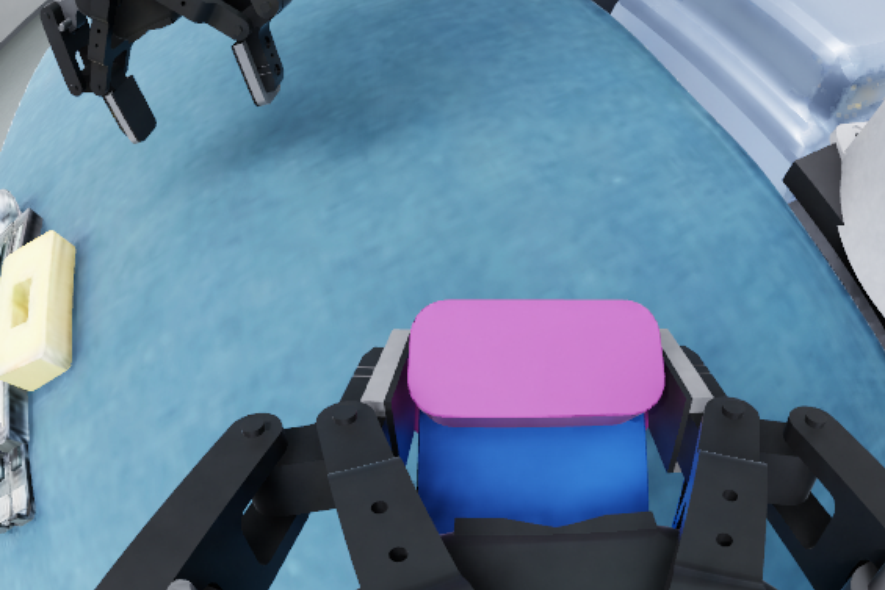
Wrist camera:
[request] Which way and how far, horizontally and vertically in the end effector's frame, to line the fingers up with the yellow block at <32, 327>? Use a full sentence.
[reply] To line the gripper up with the yellow block at <32, 327> in its own frame, it should move 331 mm to the left and 33 mm down.
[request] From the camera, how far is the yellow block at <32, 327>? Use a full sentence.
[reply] Seen from the camera, the yellow block at <32, 327> lies at a depth of 209 mm.
